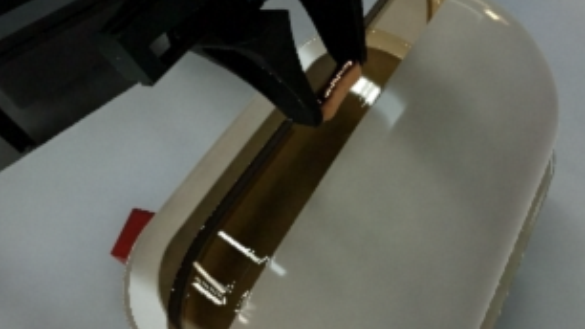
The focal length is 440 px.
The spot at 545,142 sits 29 cm from the camera.
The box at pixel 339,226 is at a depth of 21 cm.
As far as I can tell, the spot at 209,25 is 19 cm from the camera.
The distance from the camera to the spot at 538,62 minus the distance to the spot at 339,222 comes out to 7 cm.
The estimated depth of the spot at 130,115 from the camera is 57 cm.
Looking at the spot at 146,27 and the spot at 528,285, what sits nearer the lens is the spot at 146,27.
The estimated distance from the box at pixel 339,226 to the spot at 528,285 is 34 cm.
